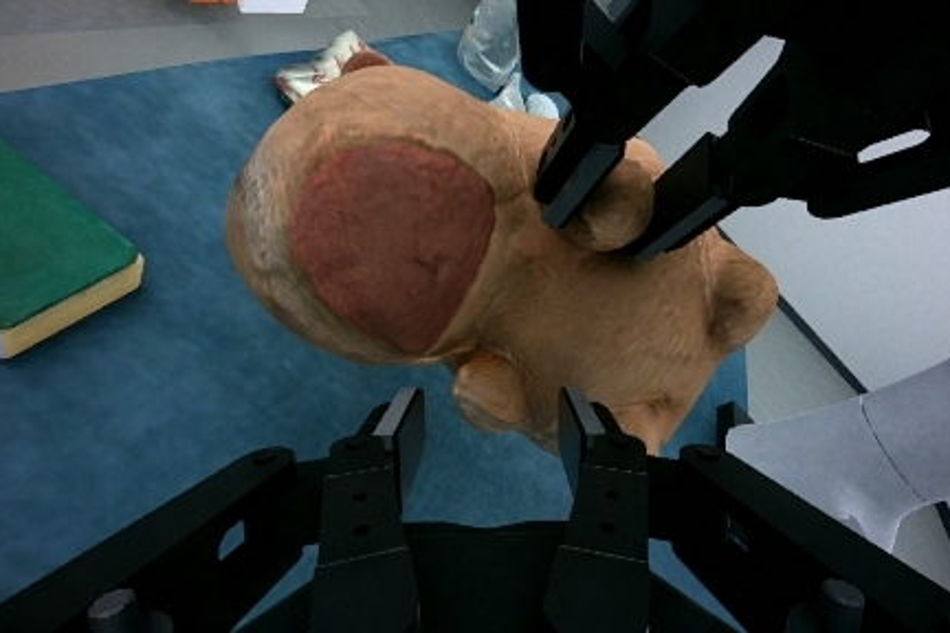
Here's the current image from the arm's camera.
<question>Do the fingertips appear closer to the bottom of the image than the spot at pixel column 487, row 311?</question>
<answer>Yes</answer>
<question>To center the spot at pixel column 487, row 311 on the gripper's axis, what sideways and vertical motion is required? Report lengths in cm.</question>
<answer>Left by 0.2 cm, up by 3.0 cm</answer>
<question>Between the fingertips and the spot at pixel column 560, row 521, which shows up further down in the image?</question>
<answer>The spot at pixel column 560, row 521</answer>
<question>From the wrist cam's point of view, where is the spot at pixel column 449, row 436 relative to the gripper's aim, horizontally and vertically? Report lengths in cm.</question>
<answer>Left by 3.3 cm, down by 9.0 cm</answer>
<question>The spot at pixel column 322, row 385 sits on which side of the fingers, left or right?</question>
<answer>Left</answer>
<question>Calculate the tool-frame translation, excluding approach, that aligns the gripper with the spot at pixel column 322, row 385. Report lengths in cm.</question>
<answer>Left by 11.0 cm, down by 4.0 cm</answer>
